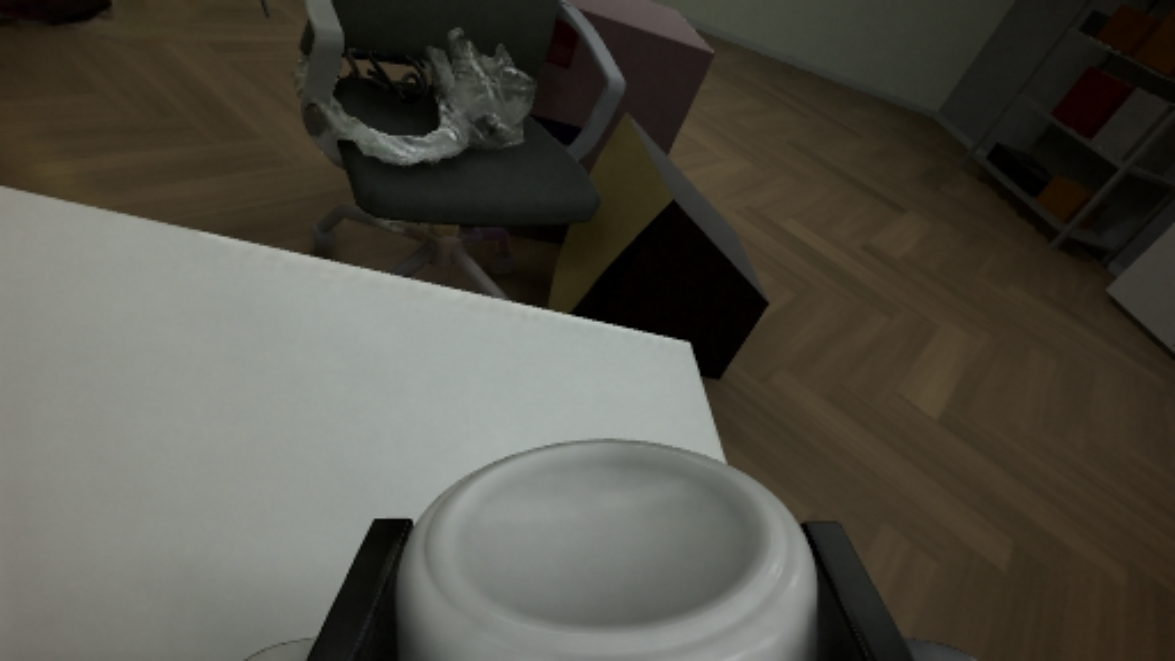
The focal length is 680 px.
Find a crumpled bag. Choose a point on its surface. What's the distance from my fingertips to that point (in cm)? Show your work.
Where the fingertips would meet: at (604, 534), depth: about 13.0 cm
Crumpled bag: at (492, 122), depth: about 125.9 cm
Ahead = object depth - fingertip depth = 125.9 - 13.0 = 112.9 cm
Right of the fingertips: about -18.0 cm
Down from the fingertips: about -42.5 cm
Distance = sqrt(ahead^2 + right^2 + down^2) = sqrt(112.9^2 + (-18.0)^2 + (-42.5)^2) = 122.0 cm
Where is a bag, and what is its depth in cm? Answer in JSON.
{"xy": [450, 115], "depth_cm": 123.6}
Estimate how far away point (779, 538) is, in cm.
10.7
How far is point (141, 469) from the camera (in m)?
0.305
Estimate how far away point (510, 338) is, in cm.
46.2
